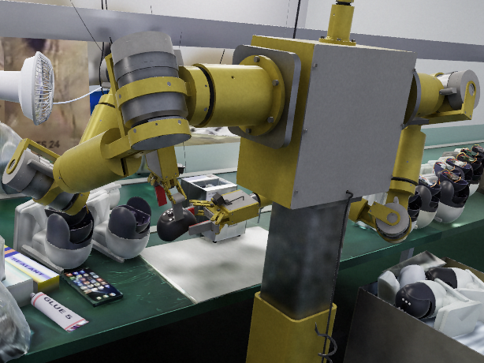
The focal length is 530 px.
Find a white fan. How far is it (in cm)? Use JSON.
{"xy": [27, 96], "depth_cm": 110.1}
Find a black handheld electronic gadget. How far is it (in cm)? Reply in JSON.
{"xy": [94, 285], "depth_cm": 124.5}
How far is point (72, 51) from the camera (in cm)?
255.2
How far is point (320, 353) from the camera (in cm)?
115.8
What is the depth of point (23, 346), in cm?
98.9
